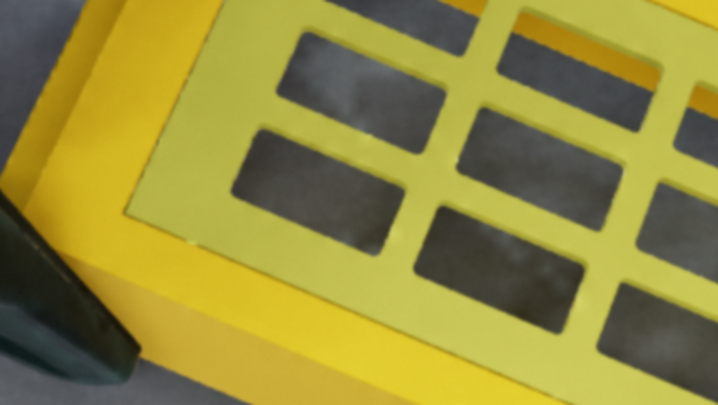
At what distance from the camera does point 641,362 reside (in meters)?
0.267

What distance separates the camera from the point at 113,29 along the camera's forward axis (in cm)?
22.2

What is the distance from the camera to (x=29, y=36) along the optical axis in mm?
286

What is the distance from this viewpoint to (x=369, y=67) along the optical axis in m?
0.284

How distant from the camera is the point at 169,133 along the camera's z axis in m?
0.219

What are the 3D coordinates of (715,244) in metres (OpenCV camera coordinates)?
(0.050, 0.006, 0.273)

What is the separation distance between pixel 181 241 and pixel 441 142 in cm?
3.2

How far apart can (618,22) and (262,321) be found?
5.6 cm

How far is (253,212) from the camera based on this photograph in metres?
0.218

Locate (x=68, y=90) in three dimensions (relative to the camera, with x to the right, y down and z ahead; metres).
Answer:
(-0.033, -0.013, 0.223)

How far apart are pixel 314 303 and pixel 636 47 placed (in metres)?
0.050

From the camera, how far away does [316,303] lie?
0.215 m

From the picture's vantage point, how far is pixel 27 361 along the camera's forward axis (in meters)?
0.242

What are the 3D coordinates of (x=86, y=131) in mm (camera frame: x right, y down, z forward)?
(-30, -8, 218)

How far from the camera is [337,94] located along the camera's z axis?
0.283 metres
